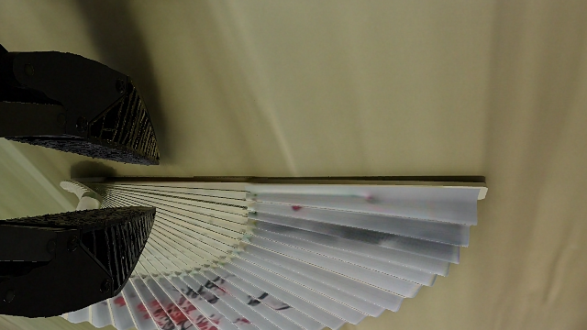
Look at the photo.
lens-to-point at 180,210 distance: 0.234 metres
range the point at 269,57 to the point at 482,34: 0.075 metres
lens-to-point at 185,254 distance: 0.264 metres
